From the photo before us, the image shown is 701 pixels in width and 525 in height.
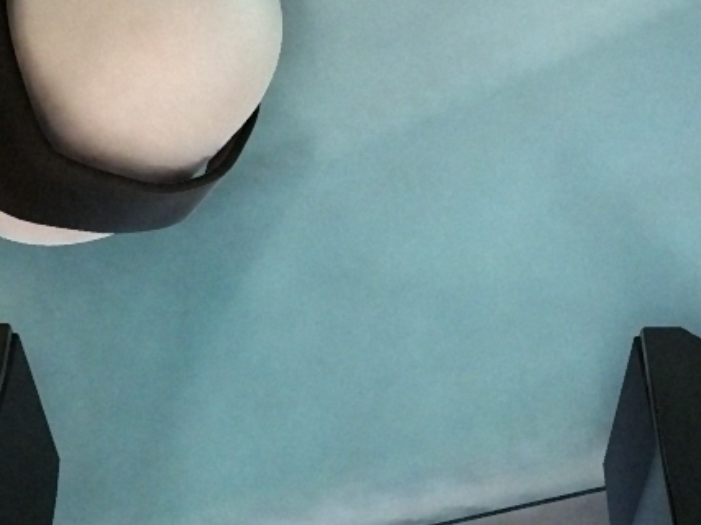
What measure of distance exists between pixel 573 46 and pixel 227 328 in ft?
0.212

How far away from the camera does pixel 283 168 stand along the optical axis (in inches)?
6.96

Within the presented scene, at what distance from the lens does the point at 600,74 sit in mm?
145

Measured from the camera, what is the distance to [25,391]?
0.340ft

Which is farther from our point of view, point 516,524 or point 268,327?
point 268,327

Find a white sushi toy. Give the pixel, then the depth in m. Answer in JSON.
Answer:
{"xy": [127, 114], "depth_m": 0.122}

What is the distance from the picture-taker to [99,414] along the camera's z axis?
0.173 m

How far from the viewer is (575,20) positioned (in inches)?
5.86

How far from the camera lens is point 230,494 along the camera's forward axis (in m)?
0.157

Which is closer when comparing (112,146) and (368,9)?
(112,146)

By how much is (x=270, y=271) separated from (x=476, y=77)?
0.137ft

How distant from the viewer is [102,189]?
12.5 centimetres

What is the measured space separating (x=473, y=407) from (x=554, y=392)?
11 millimetres

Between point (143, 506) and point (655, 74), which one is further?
point (143, 506)

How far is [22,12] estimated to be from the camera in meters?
0.125

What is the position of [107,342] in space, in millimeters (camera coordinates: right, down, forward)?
(-38, 12, 178)

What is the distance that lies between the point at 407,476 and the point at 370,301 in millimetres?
26

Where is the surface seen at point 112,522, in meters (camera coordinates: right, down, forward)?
(-0.034, 0.037, 0.165)
